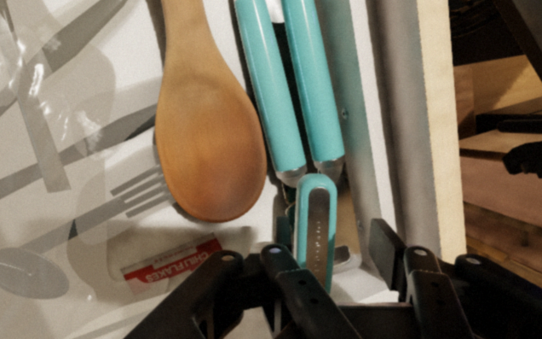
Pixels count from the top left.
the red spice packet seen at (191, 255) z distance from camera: 21.6 cm
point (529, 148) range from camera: 36.5 cm
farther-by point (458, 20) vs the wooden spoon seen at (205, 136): 14.5 cm
